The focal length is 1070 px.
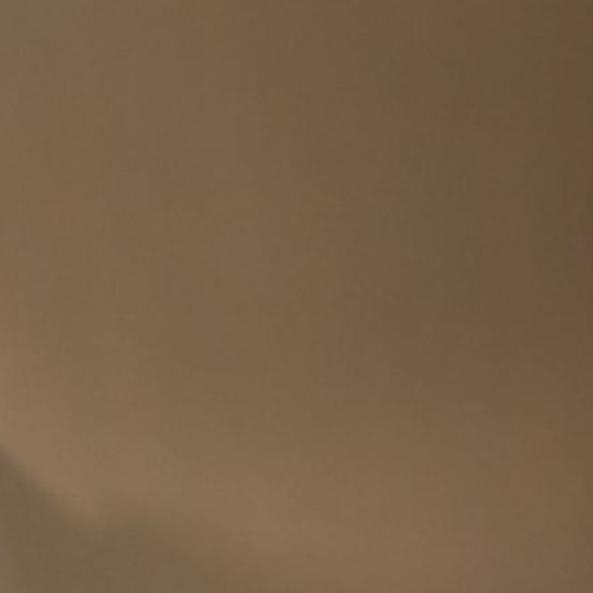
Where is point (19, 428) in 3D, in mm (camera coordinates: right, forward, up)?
(-17, 67, -8)

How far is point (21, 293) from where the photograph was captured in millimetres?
65

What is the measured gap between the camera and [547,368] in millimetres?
61

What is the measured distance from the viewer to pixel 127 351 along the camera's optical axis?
0.202ft

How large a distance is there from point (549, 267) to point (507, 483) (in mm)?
13

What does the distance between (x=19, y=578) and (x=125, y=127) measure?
0.030m

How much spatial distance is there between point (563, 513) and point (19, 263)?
3.5 cm

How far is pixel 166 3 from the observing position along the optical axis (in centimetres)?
6.0

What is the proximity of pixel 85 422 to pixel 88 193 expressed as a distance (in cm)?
1.3

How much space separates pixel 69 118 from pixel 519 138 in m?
0.025

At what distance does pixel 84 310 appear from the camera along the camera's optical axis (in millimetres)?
63

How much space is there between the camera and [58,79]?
62mm

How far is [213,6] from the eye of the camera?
5.9cm

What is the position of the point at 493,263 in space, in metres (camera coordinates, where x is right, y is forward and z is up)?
(0.011, 0.060, 0.002)

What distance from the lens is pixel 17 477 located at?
0.223ft

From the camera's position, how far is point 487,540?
0.060 m

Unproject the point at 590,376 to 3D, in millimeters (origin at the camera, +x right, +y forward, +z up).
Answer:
(17, 62, -5)
